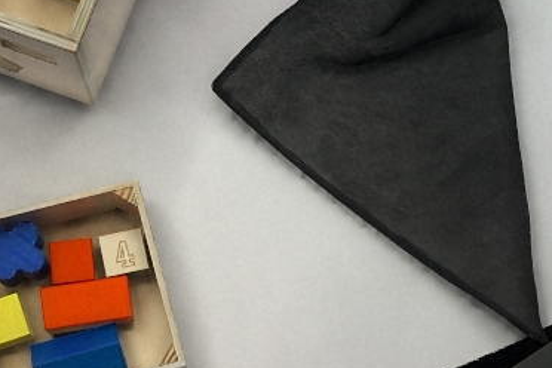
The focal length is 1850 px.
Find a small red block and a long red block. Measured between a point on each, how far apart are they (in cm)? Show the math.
Small red block: at (82, 260), depth ≈ 125.4 cm
Long red block: at (61, 318), depth ≈ 124.4 cm
Difference across the image ≈ 4.0 cm
Depth difference = 125.4 - 124.4 = 1.0 cm
Total distance = √(difference across the image² + depth difference²) = √(4.0² + 1.0²) = 4.1 cm
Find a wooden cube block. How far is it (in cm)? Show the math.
Position in the image: (129, 251)
Edges: (102, 260), (146, 250)
Span in pixels = √((146 - 102)² + (260 - 250)²) = 45 px
Physical span ≈ 3.0 cm
Distance = focal length × physical span / span in pixels = 1850 × 3.0 / 45 = 123.3 cm
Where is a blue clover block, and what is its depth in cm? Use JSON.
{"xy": [17, 245], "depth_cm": 124.1}
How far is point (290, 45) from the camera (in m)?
1.304
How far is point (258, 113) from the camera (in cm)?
130.4
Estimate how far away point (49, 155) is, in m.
1.298
